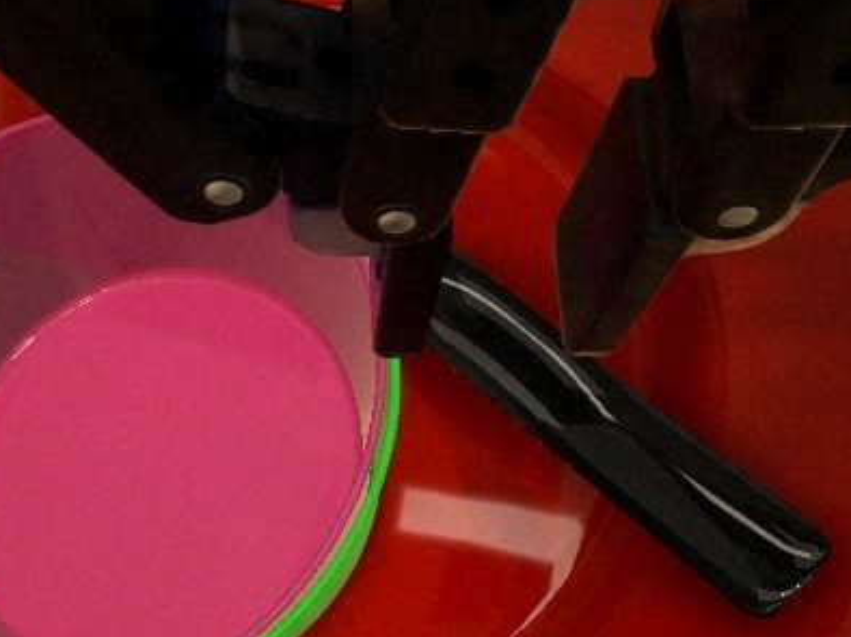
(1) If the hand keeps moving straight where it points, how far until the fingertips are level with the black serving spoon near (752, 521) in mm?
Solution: 40 millimeters
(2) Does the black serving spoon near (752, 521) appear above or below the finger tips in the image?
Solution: below
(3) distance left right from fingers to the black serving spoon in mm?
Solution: 53 millimeters right
